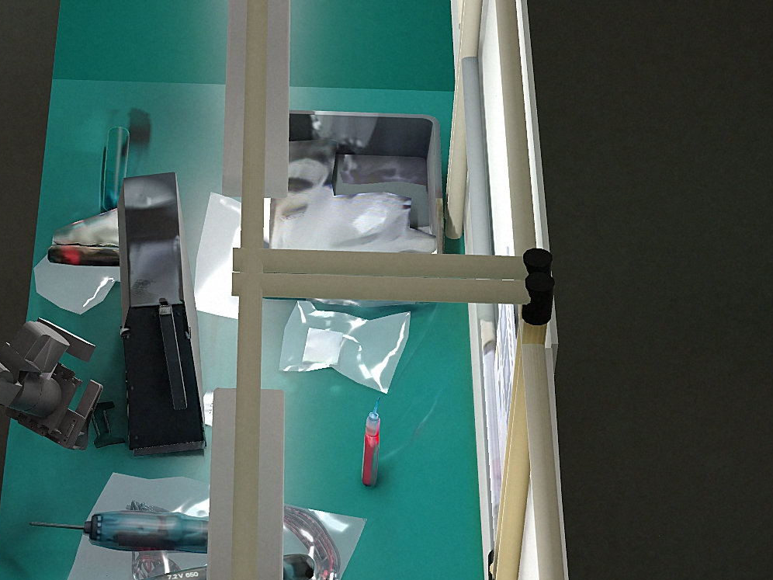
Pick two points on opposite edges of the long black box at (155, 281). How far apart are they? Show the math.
Physical size ≈ 41.9 cm
Edges: (147, 174), (168, 452)
Size in the image = sqrt((168 - 147)^2 + (452 - 174)^2) = 279 px
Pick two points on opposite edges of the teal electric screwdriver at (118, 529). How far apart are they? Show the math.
Physical size ≈ 5.7 cm
Edges: (117, 550), (119, 510)
Size in the image = sqrt((119 - 117)^2 + (550 - 510)^2) = 40 px
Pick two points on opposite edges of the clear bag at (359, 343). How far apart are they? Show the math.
Physical size ≈ 19.3 cm
Edges: (284, 327), (401, 353)
Size in the image = sqrt((401 - 284)^2 + (353 - 327)^2) = 120 px
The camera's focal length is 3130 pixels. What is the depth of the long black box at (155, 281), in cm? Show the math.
Depth = focal length * physical size / size in the image = 3130 * 41.9 / 279 = 470.1 cm
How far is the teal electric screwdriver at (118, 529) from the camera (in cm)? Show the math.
Depth = focal length * physical size / size in the image = 3130 * 5.7 / 40 = 446.0 cm
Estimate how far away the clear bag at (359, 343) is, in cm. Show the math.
Depth = focal length * physical size / size in the image = 3130 * 19.3 / 120 = 503.4 cm
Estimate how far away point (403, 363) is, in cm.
484.3
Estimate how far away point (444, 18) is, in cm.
554.4
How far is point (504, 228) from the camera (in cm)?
437.4
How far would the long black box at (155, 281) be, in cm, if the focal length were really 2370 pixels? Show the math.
Depth = focal length * physical size / size in the image = 2370 * 41.9 / 279 = 355.9 cm
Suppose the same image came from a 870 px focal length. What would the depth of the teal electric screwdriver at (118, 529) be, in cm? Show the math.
Depth = focal length * physical size / size in the image = 870 * 5.7 / 40 = 124.0 cm
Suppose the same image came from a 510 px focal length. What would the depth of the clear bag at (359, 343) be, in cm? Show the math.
Depth = focal length * physical size / size in the image = 510 * 19.3 / 120 = 82.0 cm
